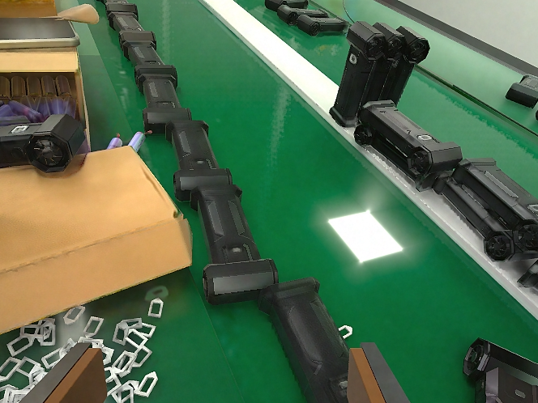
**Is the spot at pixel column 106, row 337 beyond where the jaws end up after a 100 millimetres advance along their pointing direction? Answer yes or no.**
Yes.

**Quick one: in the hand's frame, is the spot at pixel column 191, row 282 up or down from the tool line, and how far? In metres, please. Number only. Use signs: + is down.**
0.082

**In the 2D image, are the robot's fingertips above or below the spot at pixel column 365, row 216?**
Below.

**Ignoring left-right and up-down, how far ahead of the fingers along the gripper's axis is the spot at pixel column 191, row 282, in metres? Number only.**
0.256

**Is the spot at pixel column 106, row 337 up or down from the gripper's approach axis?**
down

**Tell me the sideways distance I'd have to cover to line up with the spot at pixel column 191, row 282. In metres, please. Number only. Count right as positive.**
-0.063

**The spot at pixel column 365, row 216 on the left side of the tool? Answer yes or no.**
No.

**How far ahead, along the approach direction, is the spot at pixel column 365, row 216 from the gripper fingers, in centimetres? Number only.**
42.0

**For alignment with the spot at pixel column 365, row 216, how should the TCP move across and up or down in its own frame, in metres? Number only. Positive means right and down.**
[0.145, 0.054]

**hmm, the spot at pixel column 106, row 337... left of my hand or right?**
left

